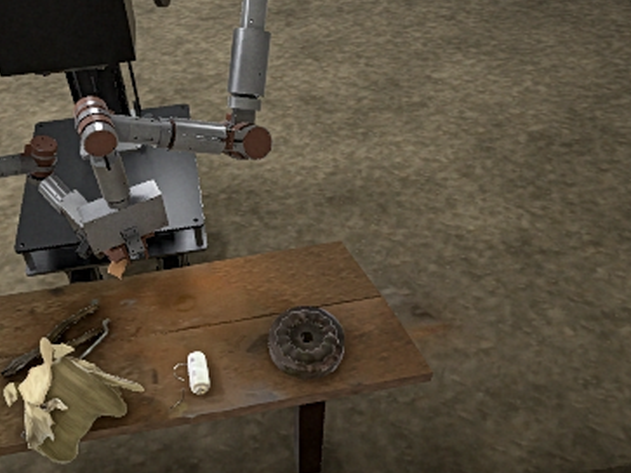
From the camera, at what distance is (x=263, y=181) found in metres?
2.190

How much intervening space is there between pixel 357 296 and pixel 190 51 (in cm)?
187.4

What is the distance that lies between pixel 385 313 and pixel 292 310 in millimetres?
185

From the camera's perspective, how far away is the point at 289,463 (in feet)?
5.067

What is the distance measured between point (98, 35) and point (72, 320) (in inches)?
22.77

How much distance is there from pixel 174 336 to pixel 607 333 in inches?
48.54

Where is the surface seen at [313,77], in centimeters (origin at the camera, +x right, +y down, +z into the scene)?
(-0.9, -68.5, 262.6)

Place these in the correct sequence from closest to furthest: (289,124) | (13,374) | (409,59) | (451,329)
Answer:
1. (13,374)
2. (451,329)
3. (289,124)
4. (409,59)

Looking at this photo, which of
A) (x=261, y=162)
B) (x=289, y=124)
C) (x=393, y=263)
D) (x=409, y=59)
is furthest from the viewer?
(x=409, y=59)

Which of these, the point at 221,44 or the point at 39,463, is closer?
the point at 39,463

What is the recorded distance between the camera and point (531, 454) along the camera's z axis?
1.589 metres

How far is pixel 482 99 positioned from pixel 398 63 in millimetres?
404

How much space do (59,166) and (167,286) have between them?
62.4 cm

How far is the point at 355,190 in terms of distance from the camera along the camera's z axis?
2172 millimetres

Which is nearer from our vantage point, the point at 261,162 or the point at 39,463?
the point at 39,463

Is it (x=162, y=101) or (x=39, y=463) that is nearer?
(x=39, y=463)

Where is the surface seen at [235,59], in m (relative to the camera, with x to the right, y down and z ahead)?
(-0.152, -0.335, 1.144)

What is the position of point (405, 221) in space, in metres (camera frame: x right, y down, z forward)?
(0.292, -0.053, 2.080)

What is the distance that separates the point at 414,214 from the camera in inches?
82.76

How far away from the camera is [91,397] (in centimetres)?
104.1

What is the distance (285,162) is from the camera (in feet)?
7.415

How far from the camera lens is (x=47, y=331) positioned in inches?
47.70

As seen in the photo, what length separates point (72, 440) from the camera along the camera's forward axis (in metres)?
1.035
